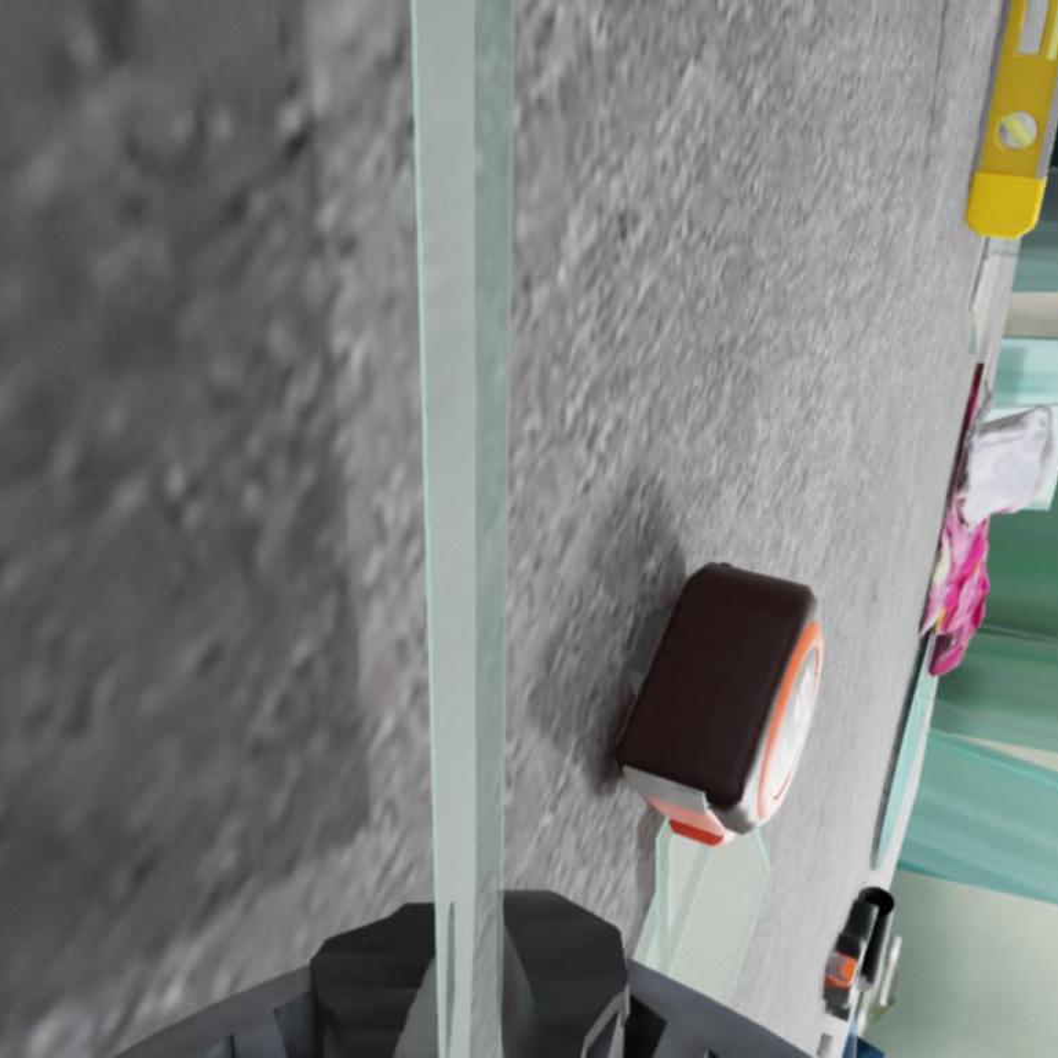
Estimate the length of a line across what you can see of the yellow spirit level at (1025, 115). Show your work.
True size ≈ 4.0 cm
Edges: (985, 108), (1057, 122)
Size in the image = √((1057 − 985)² + (122 − 108)²) = 73 px
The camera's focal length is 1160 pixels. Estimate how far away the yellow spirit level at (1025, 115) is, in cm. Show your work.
Depth = focal length × true size / size in the image = 1160 × 4.0 / 73 = 63.6 cm
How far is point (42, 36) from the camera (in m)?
0.092
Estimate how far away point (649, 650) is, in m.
0.279
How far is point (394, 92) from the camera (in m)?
0.138
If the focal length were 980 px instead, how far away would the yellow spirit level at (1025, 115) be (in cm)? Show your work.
Depth = focal length × true size / size in the image = 980 × 4.0 / 73 = 53.7 cm
